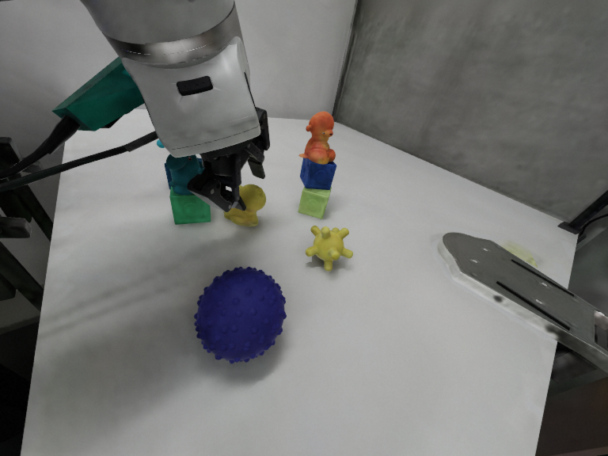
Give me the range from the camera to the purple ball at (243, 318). The estimated depth of the purple ball at (243, 318) from the camera is 172 millimetres.
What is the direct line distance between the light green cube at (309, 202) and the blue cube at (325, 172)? As the crow flies, the light green cube at (309, 202) to the blue cube at (325, 172) is 66 millimetres.
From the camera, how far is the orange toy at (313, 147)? In camera coordinates, the orange toy at (313, 147) has a depth of 386 millimetres.
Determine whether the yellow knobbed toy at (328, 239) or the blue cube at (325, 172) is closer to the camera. Out of the yellow knobbed toy at (328, 239) and the blue cube at (325, 172), closest to the camera is the yellow knobbed toy.
